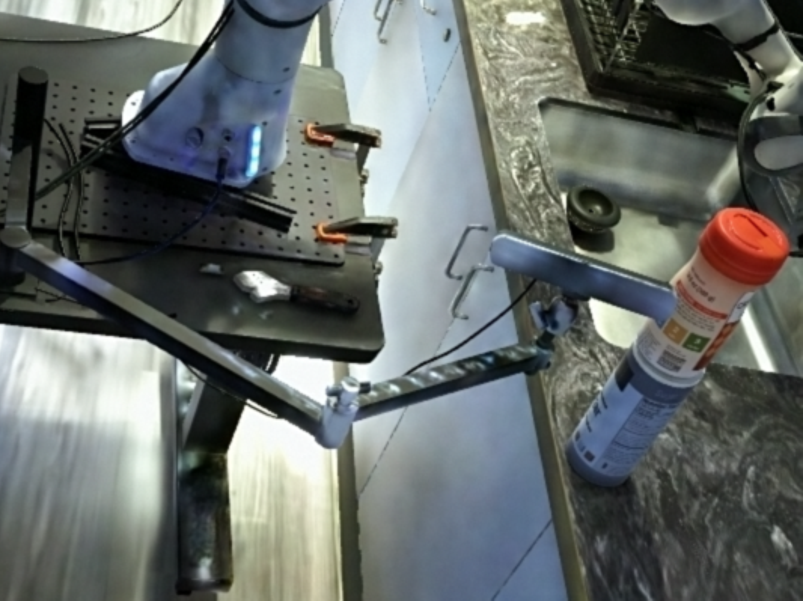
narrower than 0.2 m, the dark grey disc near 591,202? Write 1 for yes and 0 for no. 1
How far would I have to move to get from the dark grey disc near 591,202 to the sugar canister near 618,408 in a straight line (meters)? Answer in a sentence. The sugar canister near 618,408 lies at a distance from the dark grey disc near 591,202 of about 0.70 m.
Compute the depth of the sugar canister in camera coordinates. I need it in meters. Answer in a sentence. From where the picture was taken, the sugar canister is about 1.21 m away.
